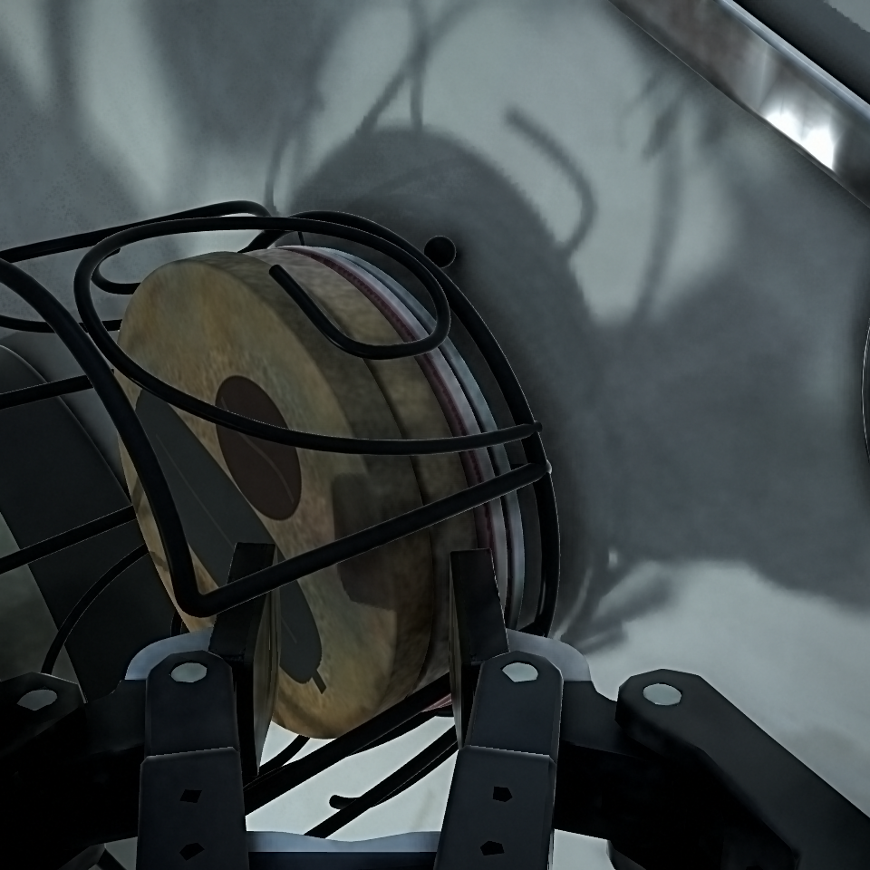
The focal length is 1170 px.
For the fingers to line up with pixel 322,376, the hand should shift 0.7cm left.
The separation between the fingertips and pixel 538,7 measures 10.3cm.
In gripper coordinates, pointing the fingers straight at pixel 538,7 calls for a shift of 2.9cm right and 9.6cm up.
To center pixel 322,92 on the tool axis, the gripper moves 1.0cm left and 7.7cm up.
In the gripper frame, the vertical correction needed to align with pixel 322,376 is 3.8cm up.
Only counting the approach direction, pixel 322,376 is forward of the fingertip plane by 0.6cm.
